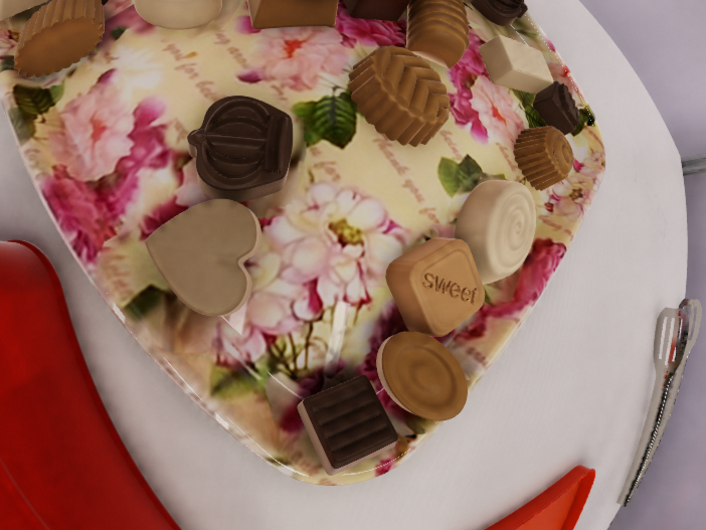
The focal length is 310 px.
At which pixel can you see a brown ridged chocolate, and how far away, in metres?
[386, 100], 0.080 metres

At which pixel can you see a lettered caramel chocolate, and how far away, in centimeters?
[415,283], 8.2 centimeters

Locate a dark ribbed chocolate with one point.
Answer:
[339,444]

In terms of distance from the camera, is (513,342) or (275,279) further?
(513,342)

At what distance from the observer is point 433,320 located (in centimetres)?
8.3

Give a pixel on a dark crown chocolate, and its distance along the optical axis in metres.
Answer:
(228, 133), 0.067 metres

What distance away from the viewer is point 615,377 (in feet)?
0.542

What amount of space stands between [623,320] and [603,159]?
0.394ft

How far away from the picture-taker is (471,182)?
105 mm

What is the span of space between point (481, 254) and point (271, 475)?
9.8 centimetres

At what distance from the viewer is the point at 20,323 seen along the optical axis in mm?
40

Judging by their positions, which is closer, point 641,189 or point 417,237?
point 417,237

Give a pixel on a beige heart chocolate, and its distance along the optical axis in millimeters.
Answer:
[199,248], 61 millimeters

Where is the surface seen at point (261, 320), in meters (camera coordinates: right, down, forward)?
(-0.024, 0.015, 0.080)

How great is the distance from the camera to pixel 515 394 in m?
0.120

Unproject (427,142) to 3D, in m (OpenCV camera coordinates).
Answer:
(0.025, -0.041, 0.097)

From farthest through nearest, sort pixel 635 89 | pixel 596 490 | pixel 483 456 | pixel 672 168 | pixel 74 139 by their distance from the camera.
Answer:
1. pixel 672 168
2. pixel 635 89
3. pixel 596 490
4. pixel 483 456
5. pixel 74 139

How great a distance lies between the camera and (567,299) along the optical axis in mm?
133

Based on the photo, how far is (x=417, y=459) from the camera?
0.102m

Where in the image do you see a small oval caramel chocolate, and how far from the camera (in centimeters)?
[403,373], 7.4 centimeters

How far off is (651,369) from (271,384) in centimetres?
36.3

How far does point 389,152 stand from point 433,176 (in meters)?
0.017

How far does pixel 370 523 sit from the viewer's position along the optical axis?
0.314ft
